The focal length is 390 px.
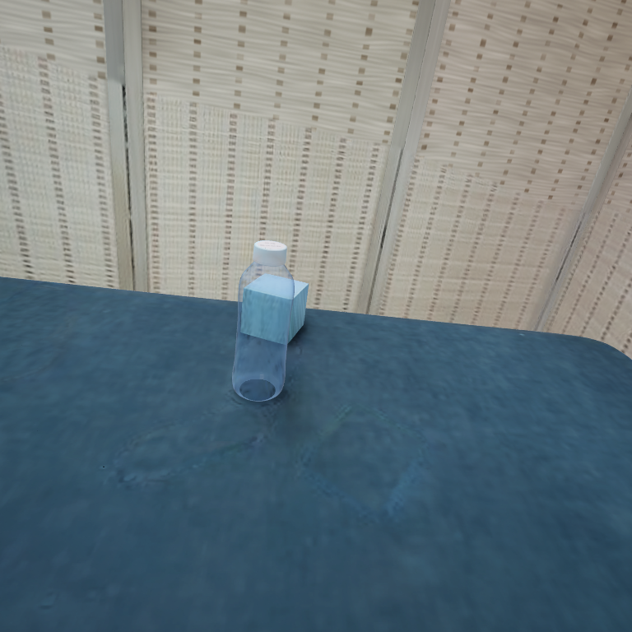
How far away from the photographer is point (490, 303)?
0.983 metres

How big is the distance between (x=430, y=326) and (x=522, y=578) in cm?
40.9

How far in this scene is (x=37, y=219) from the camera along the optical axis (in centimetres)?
69.9

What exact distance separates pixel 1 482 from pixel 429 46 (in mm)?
828

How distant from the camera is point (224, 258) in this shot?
80.0 cm

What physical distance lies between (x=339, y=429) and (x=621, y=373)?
0.478m

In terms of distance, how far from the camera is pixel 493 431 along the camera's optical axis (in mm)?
427

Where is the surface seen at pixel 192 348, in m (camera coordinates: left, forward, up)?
(0.157, 0.498, -0.041)

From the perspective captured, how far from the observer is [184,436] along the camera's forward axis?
36.3 centimetres

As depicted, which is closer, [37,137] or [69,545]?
[69,545]

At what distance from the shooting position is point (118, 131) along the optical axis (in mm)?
674

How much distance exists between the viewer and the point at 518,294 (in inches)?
38.97

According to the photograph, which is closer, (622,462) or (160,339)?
(622,462)

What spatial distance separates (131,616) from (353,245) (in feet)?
2.303

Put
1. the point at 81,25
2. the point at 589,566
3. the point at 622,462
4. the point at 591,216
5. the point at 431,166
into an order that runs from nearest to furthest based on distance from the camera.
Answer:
the point at 589,566, the point at 622,462, the point at 81,25, the point at 431,166, the point at 591,216

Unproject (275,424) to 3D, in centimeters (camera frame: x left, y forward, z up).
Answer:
(4.1, 39.3, -10.9)

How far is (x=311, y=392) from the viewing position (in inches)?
17.66

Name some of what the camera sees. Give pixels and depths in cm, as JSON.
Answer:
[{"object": "tall clear water bottle", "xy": [260, 380], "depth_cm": 40.3}]
